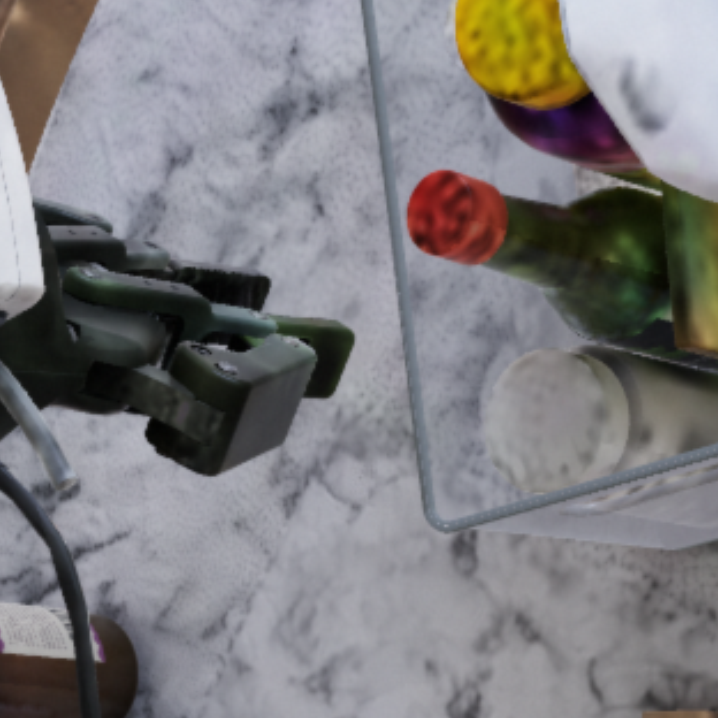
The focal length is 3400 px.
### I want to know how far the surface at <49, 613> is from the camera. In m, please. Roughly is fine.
1.3

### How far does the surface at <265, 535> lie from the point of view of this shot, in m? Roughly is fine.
1.3

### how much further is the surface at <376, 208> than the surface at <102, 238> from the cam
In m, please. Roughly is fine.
0.3

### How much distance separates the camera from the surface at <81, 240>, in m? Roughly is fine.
0.9

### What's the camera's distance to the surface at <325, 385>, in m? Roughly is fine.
0.9

